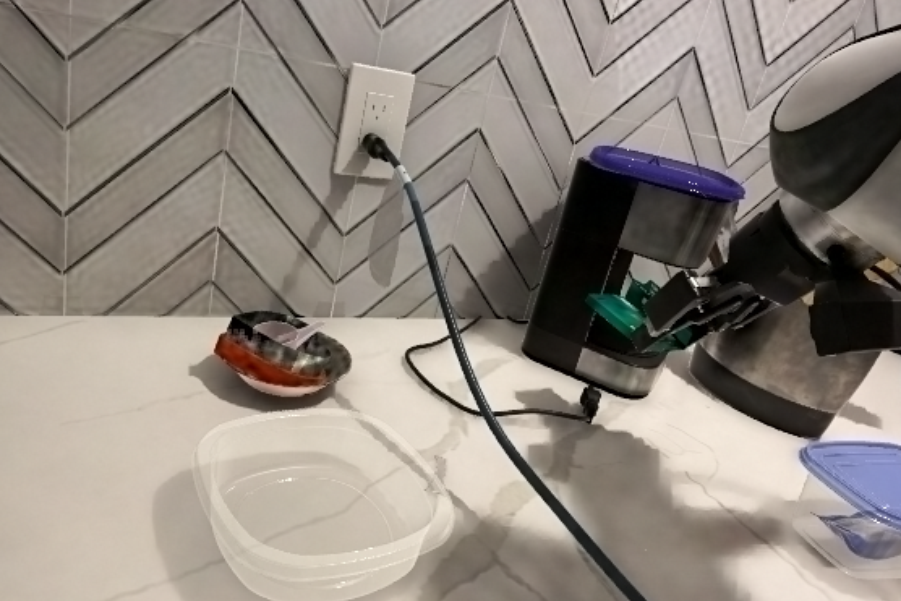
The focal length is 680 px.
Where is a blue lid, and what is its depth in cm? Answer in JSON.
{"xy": [892, 494], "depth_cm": 57.8}
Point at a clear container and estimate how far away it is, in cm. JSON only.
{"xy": [292, 509], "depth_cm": 51.1}
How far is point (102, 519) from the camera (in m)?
0.47
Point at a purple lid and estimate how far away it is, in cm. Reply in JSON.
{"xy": [728, 190], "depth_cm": 71.4}
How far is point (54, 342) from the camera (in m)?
0.66
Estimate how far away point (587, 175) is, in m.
0.77
